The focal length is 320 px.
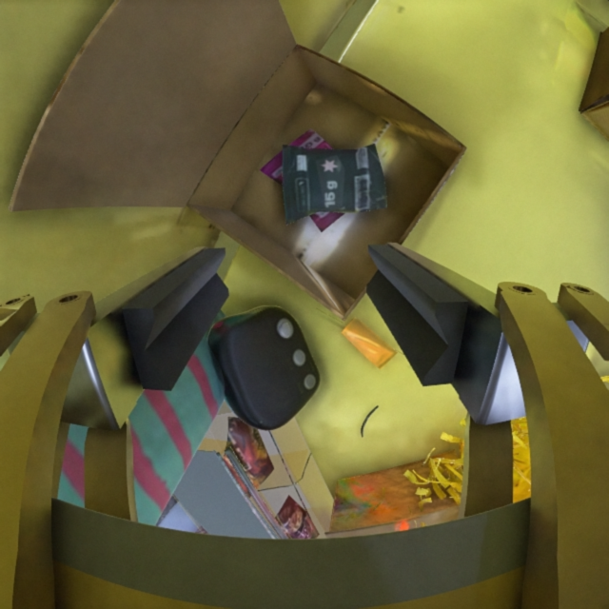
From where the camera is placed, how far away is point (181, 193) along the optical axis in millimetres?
145

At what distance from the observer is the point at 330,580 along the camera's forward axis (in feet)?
0.044

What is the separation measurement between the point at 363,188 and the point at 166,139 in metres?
0.113

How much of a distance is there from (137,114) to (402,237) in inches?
4.88

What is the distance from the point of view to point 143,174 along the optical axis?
0.107 m

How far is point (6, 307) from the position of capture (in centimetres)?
4.4

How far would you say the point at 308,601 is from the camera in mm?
12

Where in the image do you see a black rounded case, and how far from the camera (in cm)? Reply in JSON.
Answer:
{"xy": [251, 369], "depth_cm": 18.2}

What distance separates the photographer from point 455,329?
0.200 feet

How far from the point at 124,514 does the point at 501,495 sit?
5.9cm

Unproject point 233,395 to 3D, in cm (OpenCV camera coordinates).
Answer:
(-4.2, 5.4, 17.9)

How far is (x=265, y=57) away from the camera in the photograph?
0.383ft

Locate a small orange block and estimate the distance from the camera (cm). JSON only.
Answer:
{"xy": [355, 326], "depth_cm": 20.5}

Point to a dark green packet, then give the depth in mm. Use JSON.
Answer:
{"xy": [304, 188], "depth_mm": 180}

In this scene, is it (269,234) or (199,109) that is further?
(269,234)

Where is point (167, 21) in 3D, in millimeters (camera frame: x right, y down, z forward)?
(-40, -83, 60)

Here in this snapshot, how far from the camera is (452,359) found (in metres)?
0.064

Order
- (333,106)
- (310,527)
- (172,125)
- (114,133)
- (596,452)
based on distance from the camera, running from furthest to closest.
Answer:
(310,527) > (333,106) > (172,125) > (114,133) > (596,452)

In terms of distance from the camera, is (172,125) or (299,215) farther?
(299,215)

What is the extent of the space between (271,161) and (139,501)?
0.640ft
